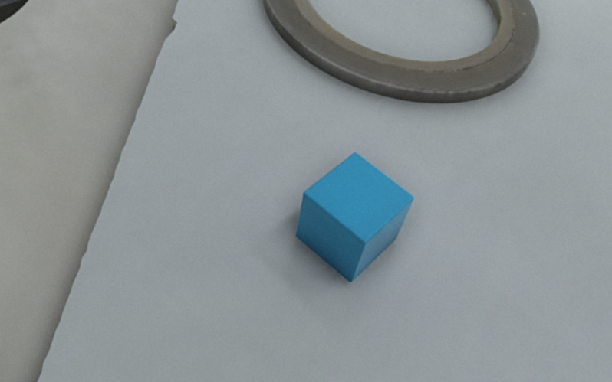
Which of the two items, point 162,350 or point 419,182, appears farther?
point 419,182

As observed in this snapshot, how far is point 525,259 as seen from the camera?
0.521ft

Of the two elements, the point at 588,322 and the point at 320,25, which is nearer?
the point at 588,322

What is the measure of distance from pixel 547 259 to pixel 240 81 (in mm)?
109

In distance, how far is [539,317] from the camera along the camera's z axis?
0.485ft

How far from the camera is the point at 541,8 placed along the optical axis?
0.24 metres

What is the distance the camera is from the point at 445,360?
138mm

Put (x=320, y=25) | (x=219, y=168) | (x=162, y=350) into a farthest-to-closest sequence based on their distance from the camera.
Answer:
(x=320, y=25)
(x=219, y=168)
(x=162, y=350)

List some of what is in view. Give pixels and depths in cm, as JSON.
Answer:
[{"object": "blue cube", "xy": [353, 231], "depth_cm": 13.4}]

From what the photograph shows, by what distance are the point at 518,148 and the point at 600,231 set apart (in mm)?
37

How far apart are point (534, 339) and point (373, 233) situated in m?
0.05

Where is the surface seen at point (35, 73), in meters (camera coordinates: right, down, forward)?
(-0.085, -0.037, 0.193)

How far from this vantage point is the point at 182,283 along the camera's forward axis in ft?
0.47

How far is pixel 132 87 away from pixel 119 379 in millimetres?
101

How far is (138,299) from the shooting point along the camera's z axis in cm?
14.0

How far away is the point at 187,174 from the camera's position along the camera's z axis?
164mm

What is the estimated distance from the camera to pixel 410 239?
0.520 ft

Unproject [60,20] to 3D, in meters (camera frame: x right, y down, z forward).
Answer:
(-0.084, -0.059, 0.210)
